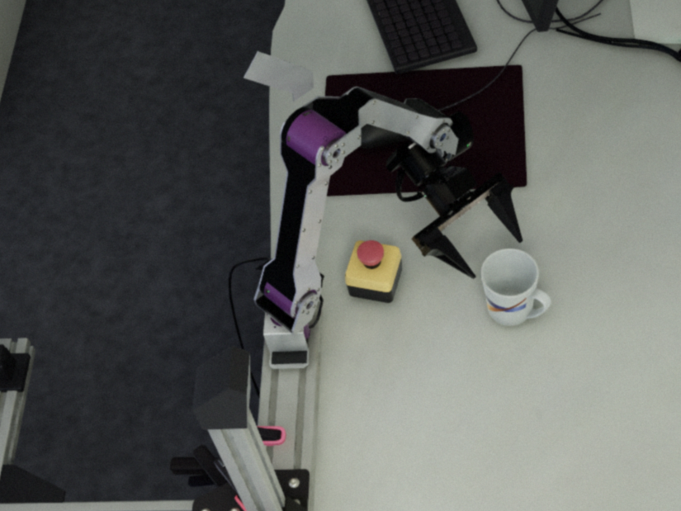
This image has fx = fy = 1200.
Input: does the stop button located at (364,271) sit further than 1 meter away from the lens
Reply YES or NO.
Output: YES
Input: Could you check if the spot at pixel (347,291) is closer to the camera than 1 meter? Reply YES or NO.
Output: NO
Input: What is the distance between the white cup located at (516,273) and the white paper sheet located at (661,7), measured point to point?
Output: 0.64 meters
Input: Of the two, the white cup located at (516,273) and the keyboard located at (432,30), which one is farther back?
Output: the keyboard
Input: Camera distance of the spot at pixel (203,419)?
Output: 1.28 meters
